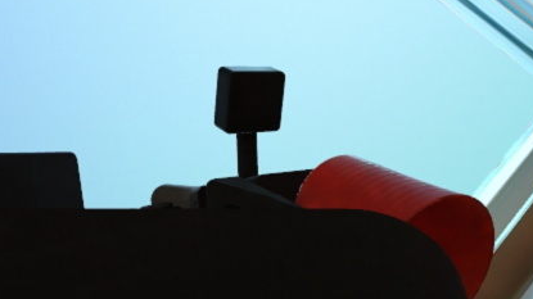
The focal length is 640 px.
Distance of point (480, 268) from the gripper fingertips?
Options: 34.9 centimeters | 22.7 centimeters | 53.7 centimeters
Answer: 22.7 centimeters
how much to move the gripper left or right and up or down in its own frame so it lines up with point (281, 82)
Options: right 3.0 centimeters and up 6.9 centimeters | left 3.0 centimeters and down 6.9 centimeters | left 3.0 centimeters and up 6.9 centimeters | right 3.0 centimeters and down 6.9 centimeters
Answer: left 3.0 centimeters and down 6.9 centimeters
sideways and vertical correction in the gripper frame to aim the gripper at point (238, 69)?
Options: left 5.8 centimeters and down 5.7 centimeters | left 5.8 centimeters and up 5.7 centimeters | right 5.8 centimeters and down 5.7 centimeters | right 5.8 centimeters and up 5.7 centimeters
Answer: left 5.8 centimeters and down 5.7 centimeters
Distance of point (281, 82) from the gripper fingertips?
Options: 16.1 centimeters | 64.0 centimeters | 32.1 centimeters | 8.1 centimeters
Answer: 32.1 centimeters
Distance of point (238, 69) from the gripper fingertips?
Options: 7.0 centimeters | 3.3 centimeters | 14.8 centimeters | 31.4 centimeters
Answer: 31.4 centimeters
